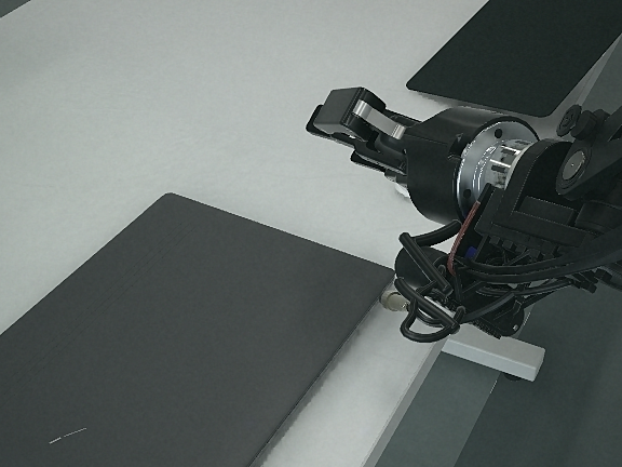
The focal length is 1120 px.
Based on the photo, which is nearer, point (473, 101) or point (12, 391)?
point (12, 391)

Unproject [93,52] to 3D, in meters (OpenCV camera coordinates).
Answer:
(-0.223, -0.186, 1.151)

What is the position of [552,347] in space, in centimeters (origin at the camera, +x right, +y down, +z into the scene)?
(42.0, 19.8, 193.6)

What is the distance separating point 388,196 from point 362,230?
0.187 feet

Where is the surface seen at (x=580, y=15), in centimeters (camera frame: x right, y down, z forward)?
(27.0, -21.8, 111.4)

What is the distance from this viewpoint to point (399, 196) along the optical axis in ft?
3.147

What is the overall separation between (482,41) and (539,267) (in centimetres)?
59.2

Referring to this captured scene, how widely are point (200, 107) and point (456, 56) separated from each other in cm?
26.5

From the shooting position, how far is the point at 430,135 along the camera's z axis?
67.2 cm

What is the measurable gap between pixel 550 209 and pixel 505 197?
30mm

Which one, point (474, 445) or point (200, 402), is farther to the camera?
point (474, 445)

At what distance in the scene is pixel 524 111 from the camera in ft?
3.370

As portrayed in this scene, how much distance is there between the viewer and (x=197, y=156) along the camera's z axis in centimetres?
99.9

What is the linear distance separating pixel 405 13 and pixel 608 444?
33.38 inches

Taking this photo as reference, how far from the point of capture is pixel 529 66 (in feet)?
3.532

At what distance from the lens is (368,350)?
2.621 ft

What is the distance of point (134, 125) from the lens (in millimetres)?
1036

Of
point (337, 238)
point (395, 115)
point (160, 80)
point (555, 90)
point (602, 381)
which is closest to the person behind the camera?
point (395, 115)

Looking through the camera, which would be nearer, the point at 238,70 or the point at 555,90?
the point at 555,90

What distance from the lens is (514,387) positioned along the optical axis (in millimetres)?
1852

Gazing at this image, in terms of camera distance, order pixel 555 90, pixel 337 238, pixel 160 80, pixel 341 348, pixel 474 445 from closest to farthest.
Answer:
pixel 341 348 → pixel 337 238 → pixel 555 90 → pixel 160 80 → pixel 474 445

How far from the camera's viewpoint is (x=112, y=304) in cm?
80.3

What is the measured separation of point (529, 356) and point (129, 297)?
1.148 metres
